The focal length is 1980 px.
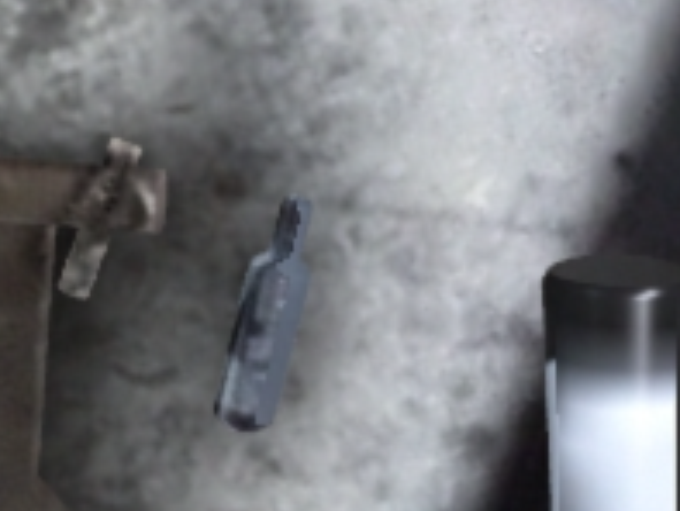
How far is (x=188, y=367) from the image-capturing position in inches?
12.92

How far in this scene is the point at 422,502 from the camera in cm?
32.9

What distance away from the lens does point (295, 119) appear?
31.7 centimetres

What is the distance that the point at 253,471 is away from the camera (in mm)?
331

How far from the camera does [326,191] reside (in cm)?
31.9

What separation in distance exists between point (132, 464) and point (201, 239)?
4.0 centimetres

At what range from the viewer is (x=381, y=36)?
31.2cm

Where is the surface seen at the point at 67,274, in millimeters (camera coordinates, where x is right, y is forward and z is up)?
(-41, 312, -3)

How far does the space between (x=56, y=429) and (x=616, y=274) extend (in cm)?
20.6

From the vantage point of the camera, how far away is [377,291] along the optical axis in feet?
1.055

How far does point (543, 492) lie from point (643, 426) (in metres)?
0.189

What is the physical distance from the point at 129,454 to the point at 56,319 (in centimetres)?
2.5

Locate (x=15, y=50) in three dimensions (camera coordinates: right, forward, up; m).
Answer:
(-0.050, 0.320, 0.032)

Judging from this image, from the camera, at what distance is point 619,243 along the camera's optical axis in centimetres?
31.5
